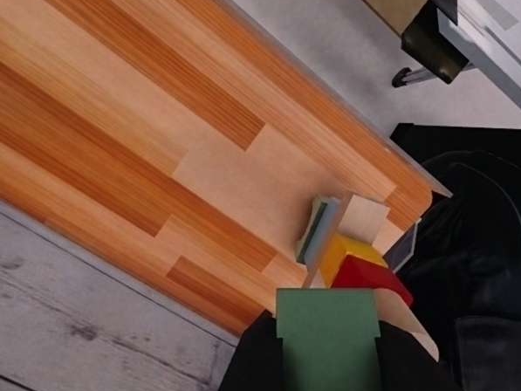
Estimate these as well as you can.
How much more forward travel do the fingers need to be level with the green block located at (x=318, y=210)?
about 0.152 m
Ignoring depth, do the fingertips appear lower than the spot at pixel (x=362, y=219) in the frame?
yes
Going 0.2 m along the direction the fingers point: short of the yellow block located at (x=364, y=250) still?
no
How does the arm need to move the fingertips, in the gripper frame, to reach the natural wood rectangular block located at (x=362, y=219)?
0.044 m right, 0.001 m up, 0.109 m forward
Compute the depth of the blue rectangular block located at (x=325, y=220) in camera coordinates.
about 0.222 m
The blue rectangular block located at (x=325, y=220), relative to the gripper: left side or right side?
right
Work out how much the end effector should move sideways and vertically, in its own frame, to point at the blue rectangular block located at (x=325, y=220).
0.023 m right, 0.012 m down
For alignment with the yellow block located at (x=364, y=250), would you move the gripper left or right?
right
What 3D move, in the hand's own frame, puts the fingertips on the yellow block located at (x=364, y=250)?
0.042 m right, 0.014 m down, 0.093 m forward
